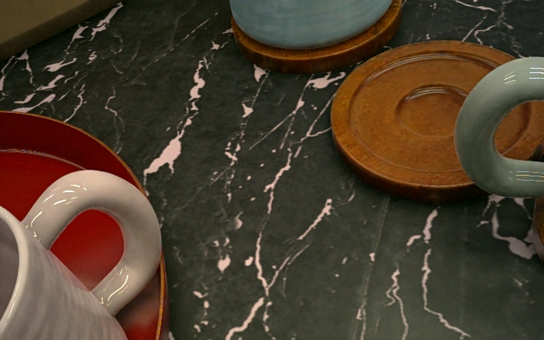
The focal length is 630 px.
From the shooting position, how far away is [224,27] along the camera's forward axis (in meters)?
0.43

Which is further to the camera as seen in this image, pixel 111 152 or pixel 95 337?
pixel 111 152

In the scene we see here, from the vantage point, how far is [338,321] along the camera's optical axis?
264 mm

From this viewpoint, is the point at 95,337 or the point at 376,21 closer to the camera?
the point at 95,337

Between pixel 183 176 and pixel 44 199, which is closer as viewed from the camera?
pixel 44 199

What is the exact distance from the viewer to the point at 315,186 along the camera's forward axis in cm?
31.7

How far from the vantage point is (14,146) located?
0.37 m

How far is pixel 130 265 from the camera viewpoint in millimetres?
264

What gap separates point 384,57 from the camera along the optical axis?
35.5 centimetres

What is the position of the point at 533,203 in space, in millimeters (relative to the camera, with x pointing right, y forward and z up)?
(119, 286, -15)

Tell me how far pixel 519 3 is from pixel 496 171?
0.598ft

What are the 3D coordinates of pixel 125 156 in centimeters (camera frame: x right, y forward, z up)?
(-8.4, 35.9, 0.8)

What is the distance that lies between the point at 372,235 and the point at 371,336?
51mm

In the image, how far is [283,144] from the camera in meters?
0.34

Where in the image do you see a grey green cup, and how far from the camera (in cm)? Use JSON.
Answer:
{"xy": [511, 77], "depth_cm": 21.3}

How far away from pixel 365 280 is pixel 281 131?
0.353 feet

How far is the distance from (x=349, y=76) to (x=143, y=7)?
0.638 feet

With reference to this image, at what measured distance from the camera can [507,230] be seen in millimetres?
279
